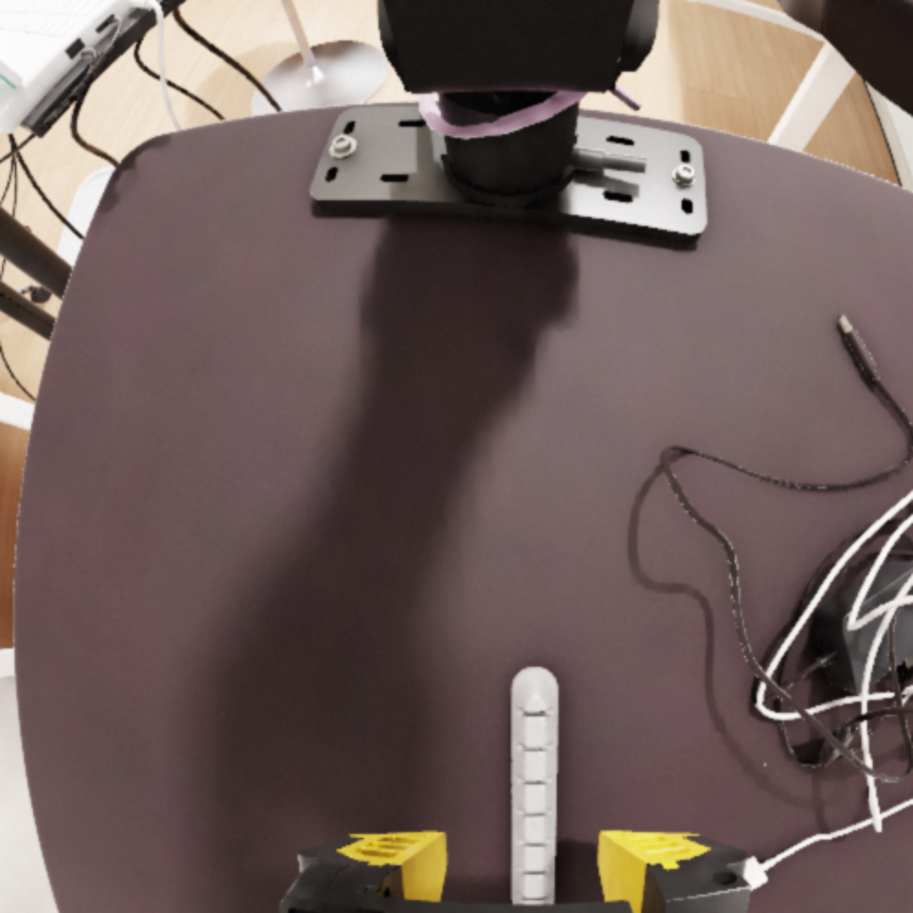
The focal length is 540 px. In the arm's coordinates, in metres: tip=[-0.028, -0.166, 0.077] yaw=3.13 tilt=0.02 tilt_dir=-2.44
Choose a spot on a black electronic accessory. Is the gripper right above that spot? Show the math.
Black electronic accessory: at (855, 651)
Where the gripper would land: (520, 801)
Offset right in the picture ≈ 0.141 m
Offset up in the picture ≈ 0.060 m
Picture right, in the arm's axes = (cos(yaw), sin(yaw)) = (cos(3.13), sin(3.13)) = (-1.000, 0.012)
Picture up, in the arm's axes = (-sin(yaw), cos(yaw)) = (-0.012, -1.000)
Move = offset right · picture right + offset up · picture up = 0.141 · (-1.000, 0.012) + 0.060 · (-0.012, -1.000) = (-0.142, -0.058) m
Target = tip + move = (-0.028, -0.166) + (-0.142, -0.058) = (-0.170, -0.224) m
Length of the move = √((-0.142)² + (-0.058)²) = 0.153 m
Lined up (within 0.02 m)? 0.153 ≥ 0.02, so no
